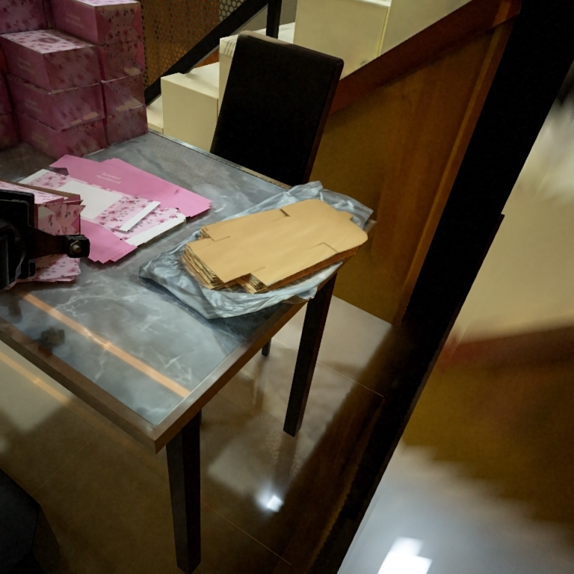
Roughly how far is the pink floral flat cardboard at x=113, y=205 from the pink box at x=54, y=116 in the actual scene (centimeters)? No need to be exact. 24
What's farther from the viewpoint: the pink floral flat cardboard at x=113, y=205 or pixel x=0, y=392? pixel x=0, y=392
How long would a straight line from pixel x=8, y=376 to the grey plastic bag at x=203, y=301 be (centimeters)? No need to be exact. 106
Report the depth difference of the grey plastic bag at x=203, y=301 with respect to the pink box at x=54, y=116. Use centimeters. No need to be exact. -23
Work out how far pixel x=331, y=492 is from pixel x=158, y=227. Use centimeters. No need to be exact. 87
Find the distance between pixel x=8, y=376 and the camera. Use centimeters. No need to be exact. 144
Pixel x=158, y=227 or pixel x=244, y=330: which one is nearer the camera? pixel x=244, y=330
